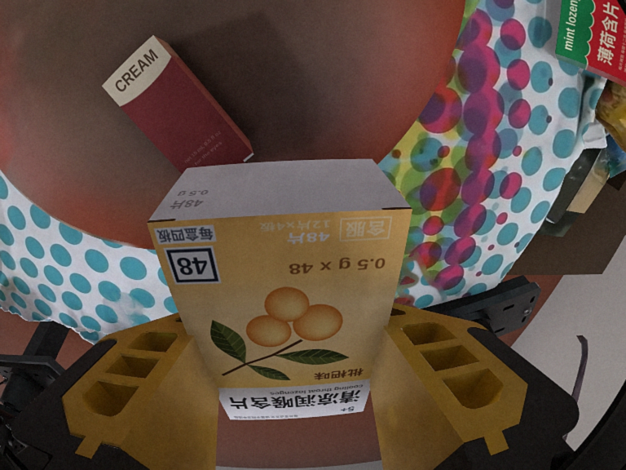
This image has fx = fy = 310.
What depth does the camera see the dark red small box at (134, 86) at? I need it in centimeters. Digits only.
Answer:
9.0
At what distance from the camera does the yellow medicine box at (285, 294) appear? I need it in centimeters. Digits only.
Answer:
6.4
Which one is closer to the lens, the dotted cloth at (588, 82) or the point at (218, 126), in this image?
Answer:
point at (218, 126)
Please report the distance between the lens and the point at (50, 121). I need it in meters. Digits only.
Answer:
0.113
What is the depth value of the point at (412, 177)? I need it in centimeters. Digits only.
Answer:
20.0
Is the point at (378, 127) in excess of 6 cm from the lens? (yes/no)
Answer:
Yes.
